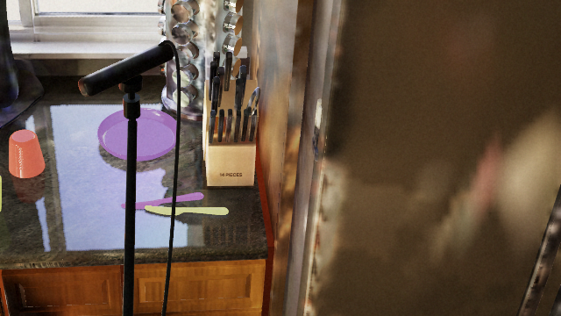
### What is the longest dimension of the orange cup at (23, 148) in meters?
Approximately 0.10 metres.

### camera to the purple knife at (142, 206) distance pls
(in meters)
Approximately 1.93 metres.

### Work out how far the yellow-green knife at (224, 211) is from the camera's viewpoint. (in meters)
Approximately 1.93 metres.

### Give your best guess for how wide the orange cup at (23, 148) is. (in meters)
Approximately 0.07 metres.

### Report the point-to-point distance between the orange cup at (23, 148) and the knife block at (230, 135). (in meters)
Approximately 0.44 metres.

